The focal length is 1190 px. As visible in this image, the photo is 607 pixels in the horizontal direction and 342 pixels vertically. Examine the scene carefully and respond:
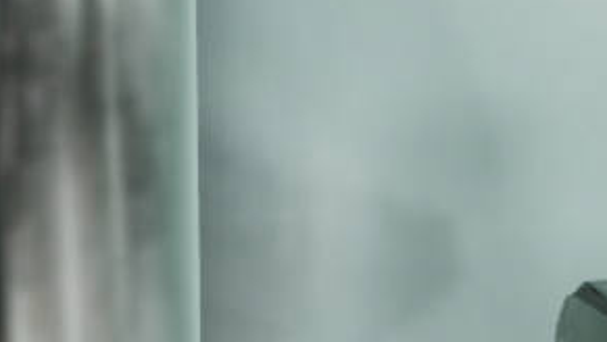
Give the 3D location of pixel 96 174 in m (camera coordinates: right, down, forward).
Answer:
(-0.021, 0.000, 0.117)

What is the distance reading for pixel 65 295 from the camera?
124 mm

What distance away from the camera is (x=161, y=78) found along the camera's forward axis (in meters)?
0.12

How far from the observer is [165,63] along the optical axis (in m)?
0.12

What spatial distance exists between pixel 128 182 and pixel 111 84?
12 millimetres

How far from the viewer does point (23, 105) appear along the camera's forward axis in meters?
0.11

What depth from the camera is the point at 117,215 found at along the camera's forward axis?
0.399ft

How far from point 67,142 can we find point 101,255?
14mm

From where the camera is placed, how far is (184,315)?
139 millimetres

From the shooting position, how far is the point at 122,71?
0.11 m

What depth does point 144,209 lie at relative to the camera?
124 millimetres

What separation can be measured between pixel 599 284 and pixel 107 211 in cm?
6.0

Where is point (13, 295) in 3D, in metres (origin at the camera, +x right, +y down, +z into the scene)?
(-0.031, 0.013, 0.124)

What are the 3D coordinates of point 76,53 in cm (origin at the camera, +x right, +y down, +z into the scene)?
(-2.1, -1.1, 10.9)

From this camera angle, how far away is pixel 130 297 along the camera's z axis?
0.421ft
